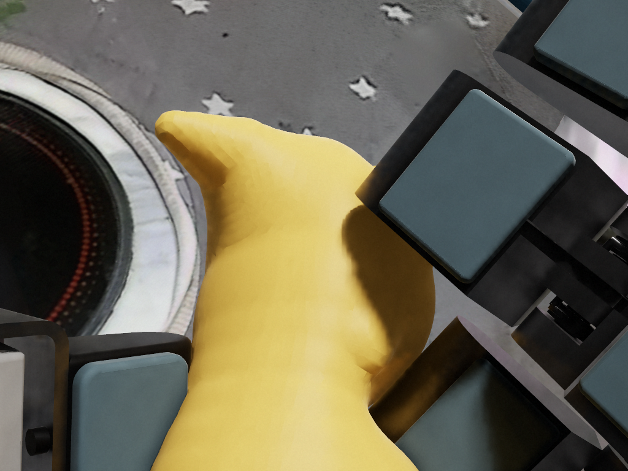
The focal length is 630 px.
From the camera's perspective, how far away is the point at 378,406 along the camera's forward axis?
0.109 m

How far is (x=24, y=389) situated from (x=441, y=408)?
6.4 centimetres

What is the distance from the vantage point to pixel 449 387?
0.102 m

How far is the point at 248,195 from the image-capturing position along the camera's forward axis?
0.110m

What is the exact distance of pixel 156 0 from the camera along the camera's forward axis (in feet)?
1.639

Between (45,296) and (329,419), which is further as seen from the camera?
(45,296)

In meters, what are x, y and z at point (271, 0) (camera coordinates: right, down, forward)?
(-0.037, -0.201, 0.542)

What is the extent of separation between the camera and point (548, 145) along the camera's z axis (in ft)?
0.270

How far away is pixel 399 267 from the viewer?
10.5 centimetres

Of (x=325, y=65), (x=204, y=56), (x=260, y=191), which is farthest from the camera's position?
(x=325, y=65)

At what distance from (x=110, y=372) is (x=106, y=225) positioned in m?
0.288

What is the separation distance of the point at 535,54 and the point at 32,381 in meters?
0.085

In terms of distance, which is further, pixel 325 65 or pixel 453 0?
pixel 453 0

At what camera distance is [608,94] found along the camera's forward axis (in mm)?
79

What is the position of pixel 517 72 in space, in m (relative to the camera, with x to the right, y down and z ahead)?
(0.031, -0.025, 0.095)

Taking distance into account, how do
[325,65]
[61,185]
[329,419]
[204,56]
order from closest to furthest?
[329,419], [61,185], [204,56], [325,65]

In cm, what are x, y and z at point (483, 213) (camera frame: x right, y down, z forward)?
(2.3, -0.3, 8.5)

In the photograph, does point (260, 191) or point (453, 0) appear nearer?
point (260, 191)

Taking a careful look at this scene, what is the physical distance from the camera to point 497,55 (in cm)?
9.4

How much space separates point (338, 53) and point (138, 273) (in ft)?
0.887

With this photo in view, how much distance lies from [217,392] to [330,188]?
0.039 m

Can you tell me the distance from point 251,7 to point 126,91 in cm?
15.4

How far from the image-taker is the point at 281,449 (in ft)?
0.280
